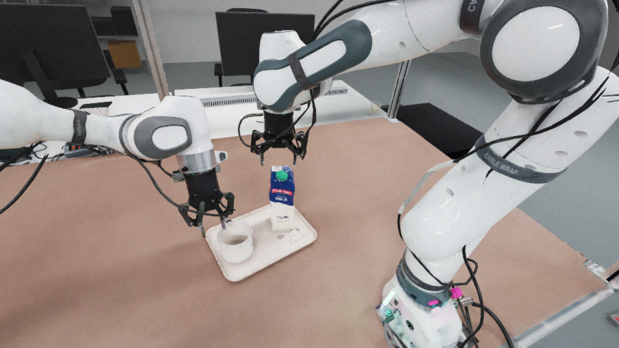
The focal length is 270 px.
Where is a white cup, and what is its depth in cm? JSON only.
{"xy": [239, 239], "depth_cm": 86.0}
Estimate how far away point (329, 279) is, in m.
0.785
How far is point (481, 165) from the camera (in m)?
0.416
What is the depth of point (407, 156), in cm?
134.9
